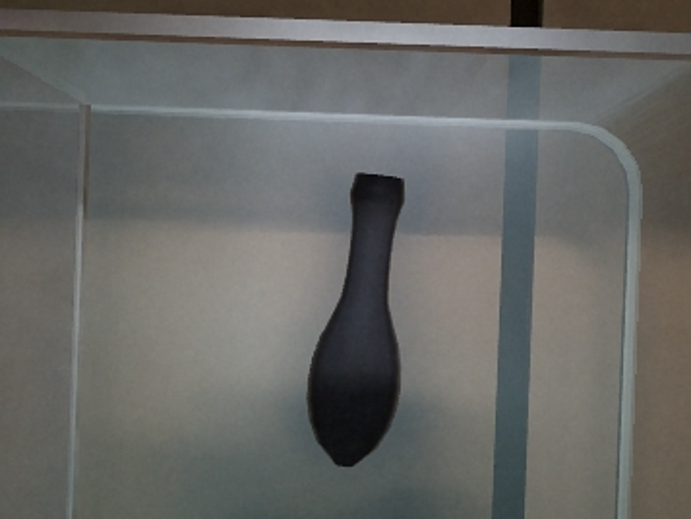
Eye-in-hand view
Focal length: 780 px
The distance separating the black balloon located at x=355, y=353 and point x=320, y=380 is roughly 7 millimeters.
Relative to the camera, the black balloon located at x=355, y=353 sits at a depth of 127 millimeters.
The range from the camera to point x=295, y=0 is 137 millimeters.
